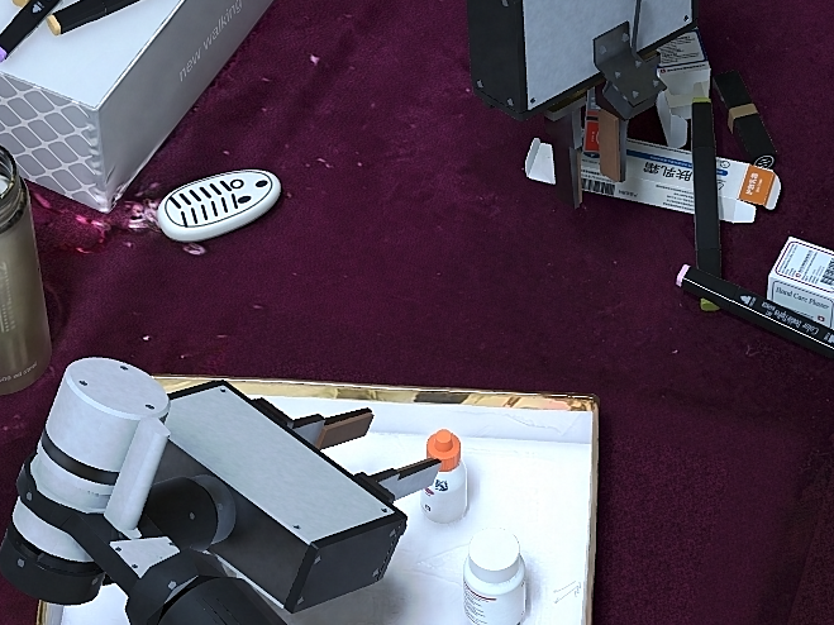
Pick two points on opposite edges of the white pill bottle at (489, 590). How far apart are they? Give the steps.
Actual size ≈ 3.5 cm
Edges: (463, 590), (524, 590)
Size in the image = 524 - 463 = 61 px
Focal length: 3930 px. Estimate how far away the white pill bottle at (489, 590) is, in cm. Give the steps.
Depth = focal length · actual size / size in the image = 3930 · 3.5 / 61 = 225.5 cm
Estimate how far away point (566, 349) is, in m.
2.409
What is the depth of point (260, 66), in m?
2.561
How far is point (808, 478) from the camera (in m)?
2.343
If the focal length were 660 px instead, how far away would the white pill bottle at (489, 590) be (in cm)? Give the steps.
Depth = focal length · actual size / size in the image = 660 · 3.5 / 61 = 37.9 cm
